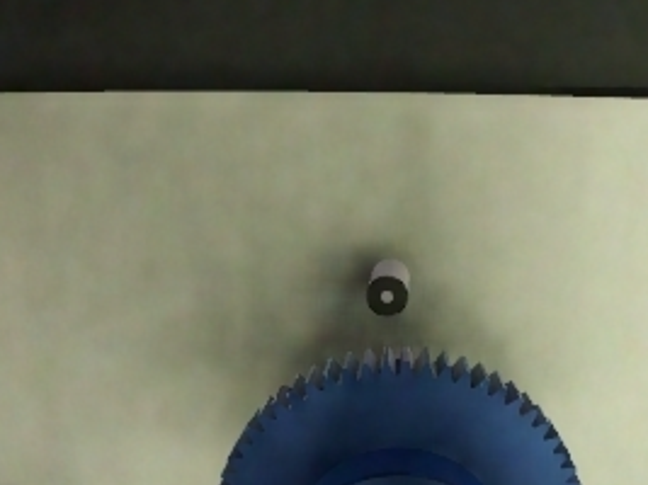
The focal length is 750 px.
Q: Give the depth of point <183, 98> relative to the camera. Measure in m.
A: 0.154 metres
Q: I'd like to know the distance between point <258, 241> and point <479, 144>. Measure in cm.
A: 5.0 centimetres
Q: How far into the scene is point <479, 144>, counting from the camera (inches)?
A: 5.8 inches
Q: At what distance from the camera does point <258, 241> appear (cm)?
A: 15.7 centimetres
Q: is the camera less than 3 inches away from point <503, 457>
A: No
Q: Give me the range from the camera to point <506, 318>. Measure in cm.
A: 15.3 centimetres
